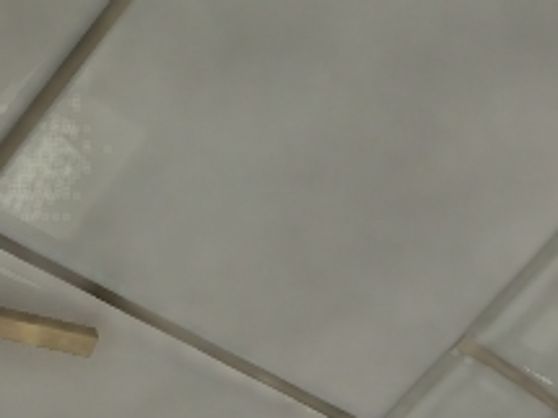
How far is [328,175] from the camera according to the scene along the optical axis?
10.83 inches

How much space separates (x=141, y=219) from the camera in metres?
0.271

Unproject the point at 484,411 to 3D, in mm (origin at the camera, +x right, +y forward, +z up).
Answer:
(42, 316, -42)

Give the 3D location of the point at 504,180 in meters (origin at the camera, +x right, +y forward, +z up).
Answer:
(0.042, 0.285, 0.005)

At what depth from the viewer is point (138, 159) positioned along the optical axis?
0.865 feet

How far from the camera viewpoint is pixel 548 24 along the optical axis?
0.269 meters

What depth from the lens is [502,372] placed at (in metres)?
0.313

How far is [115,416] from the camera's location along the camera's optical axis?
294 millimetres

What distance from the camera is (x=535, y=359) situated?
311 millimetres

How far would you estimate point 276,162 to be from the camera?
0.888 feet

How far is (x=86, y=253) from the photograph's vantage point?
272 mm

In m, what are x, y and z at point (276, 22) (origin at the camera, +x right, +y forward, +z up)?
(0.000, 0.255, 0.032)
